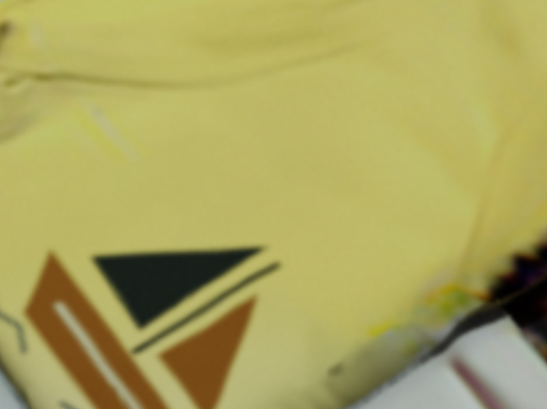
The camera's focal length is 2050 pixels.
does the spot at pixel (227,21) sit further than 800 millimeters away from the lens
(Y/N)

N

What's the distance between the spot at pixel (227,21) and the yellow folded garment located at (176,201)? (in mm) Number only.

57

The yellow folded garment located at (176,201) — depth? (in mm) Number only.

563

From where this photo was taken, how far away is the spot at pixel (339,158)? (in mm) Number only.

567

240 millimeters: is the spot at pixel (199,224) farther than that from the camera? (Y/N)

Y

